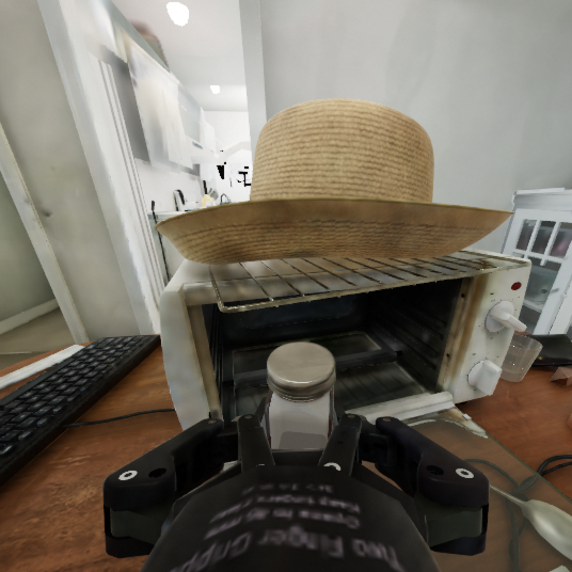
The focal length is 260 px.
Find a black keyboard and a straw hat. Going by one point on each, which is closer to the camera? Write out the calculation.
Black keyboard: pixel (50, 408), depth ≈ 32.6 cm
Straw hat: pixel (359, 193), depth ≈ 18.5 cm
Compare the depths: 18.5 < 32.6
Answer: straw hat
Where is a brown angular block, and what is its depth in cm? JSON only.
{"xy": [566, 376], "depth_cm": 37.6}
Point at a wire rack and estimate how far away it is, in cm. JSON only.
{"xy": [329, 295], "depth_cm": 15.7}
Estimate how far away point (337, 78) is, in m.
1.43
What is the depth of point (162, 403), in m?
0.36
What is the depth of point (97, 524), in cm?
22.9
